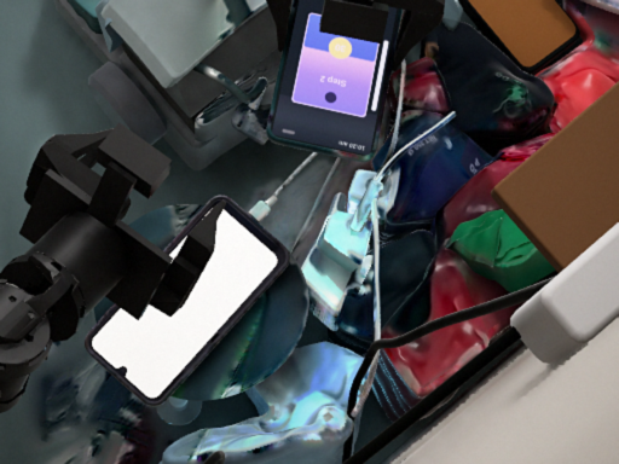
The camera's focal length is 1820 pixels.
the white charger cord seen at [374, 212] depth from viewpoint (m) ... 1.5
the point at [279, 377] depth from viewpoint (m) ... 1.5
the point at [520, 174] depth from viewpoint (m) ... 1.1
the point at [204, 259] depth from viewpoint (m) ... 1.2
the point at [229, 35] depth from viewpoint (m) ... 1.4
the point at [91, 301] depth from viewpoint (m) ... 1.2
